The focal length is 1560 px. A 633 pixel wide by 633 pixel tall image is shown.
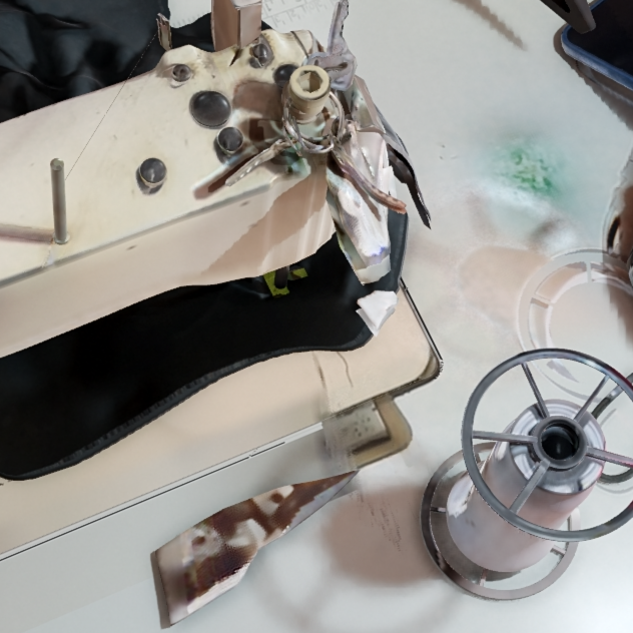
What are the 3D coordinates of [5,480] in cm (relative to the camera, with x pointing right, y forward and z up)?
(-16.3, 81.6, -8.6)

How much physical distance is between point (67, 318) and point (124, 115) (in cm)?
9.7

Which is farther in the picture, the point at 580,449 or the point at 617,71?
the point at 617,71

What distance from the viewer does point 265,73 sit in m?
0.67

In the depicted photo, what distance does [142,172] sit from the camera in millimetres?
647

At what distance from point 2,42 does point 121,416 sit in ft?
0.70

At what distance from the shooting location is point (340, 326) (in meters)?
0.85

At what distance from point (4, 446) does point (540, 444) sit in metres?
0.29

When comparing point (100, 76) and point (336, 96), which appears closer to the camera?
point (336, 96)

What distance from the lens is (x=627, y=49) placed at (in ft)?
2.97

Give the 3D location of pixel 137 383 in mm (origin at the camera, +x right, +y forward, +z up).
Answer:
(-95, 829, -35)

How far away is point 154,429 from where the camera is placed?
832 mm

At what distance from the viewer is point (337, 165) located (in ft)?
2.15

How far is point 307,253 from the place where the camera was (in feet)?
2.46

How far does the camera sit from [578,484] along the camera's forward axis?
2.260ft

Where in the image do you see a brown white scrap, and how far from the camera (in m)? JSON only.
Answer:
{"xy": [216, 563], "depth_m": 0.799}

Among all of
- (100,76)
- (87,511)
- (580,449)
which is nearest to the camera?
(580,449)

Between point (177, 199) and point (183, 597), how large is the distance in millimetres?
240
